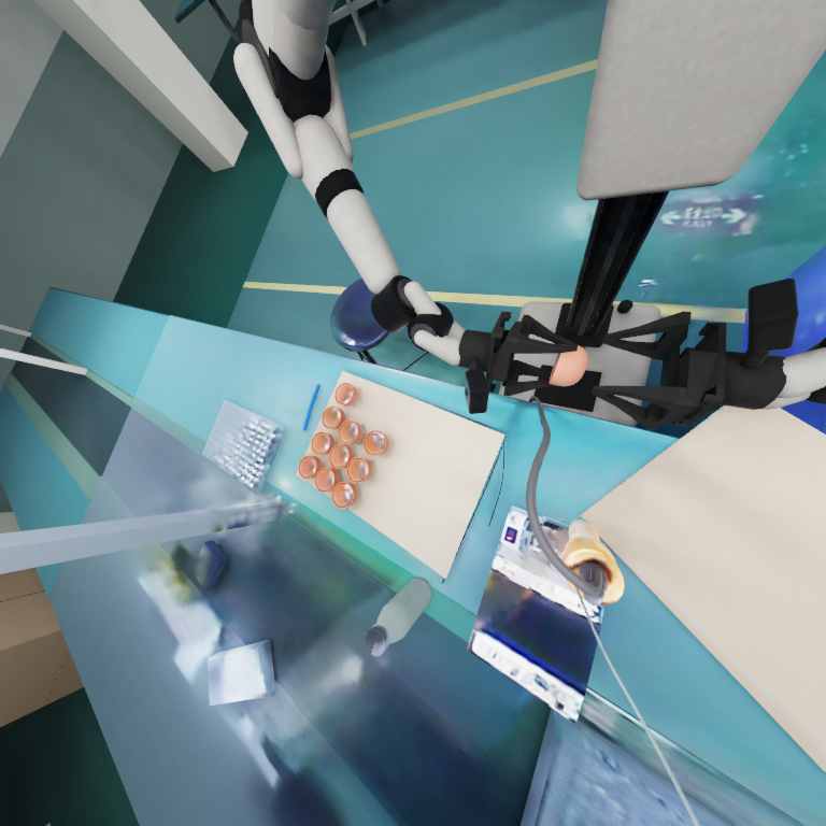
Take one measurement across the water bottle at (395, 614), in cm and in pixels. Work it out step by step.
Physical size: about 5.1 cm
Edges: (384, 606), (411, 626)
Size in the image = sqrt((411 - 384)^2 + (626 - 606)^2) = 34 px
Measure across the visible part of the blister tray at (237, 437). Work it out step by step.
Physical size: about 19.5 cm
Edges: (230, 474), (256, 413)
Size in the image = sqrt((256 - 230)^2 + (474 - 413)^2) = 66 px
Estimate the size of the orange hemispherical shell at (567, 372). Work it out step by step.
Physical size: about 4.5 cm
Edges: (563, 386), (575, 351)
Size in the image = sqrt((575 - 563)^2 + (386 - 351)^2) = 37 px
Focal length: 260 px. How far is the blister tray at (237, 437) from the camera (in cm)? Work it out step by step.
Distance = focal length * physical size / size in the image = 260 * 19.5 / 66 = 76.8 cm
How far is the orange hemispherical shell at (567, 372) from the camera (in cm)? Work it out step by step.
Distance = focal length * physical size / size in the image = 260 * 4.5 / 37 = 31.6 cm
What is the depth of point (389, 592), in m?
0.53
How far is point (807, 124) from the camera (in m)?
1.00
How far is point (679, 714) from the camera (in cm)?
33.9
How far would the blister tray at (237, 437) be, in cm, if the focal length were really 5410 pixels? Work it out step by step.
Distance = focal length * physical size / size in the image = 5410 * 19.5 / 66 = 1598.4 cm
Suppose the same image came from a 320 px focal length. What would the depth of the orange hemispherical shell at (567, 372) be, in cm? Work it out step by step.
Distance = focal length * physical size / size in the image = 320 * 4.5 / 37 = 38.9 cm
